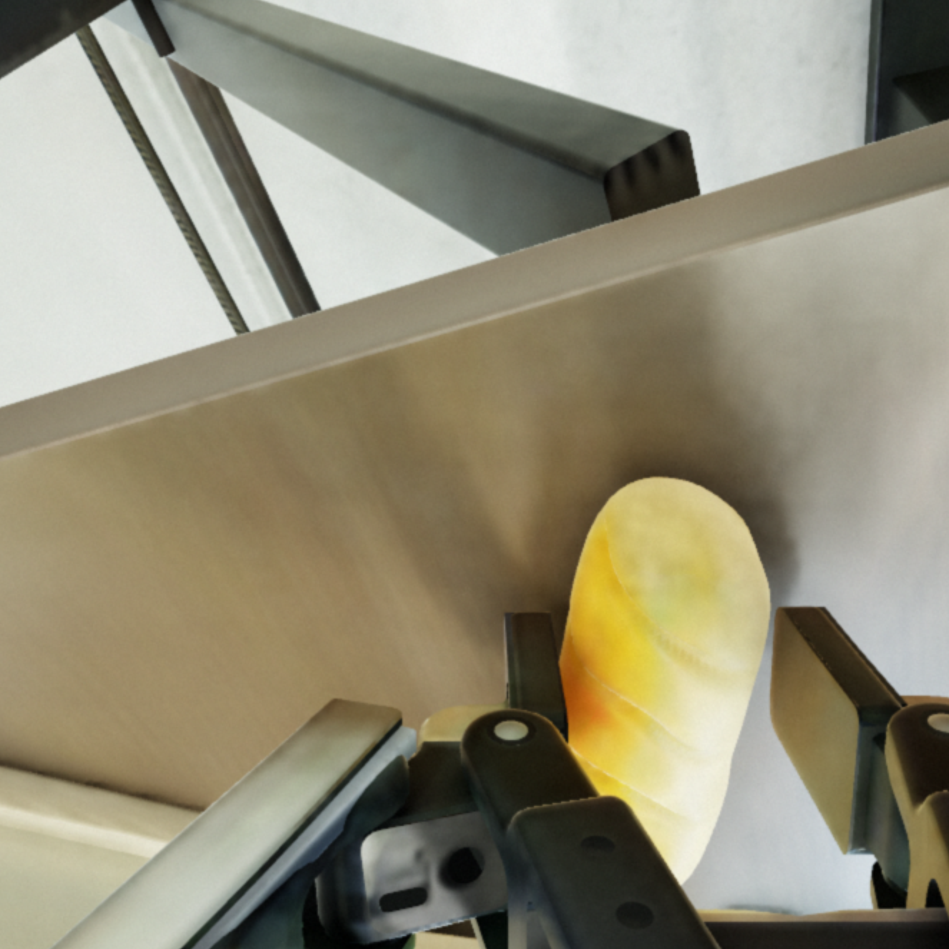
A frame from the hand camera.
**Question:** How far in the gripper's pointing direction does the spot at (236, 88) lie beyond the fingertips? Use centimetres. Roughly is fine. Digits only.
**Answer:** 20

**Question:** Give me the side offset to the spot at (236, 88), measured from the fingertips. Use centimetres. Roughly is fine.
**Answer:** left by 11

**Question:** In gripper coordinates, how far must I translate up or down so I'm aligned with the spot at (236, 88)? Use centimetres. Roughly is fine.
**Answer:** up by 11

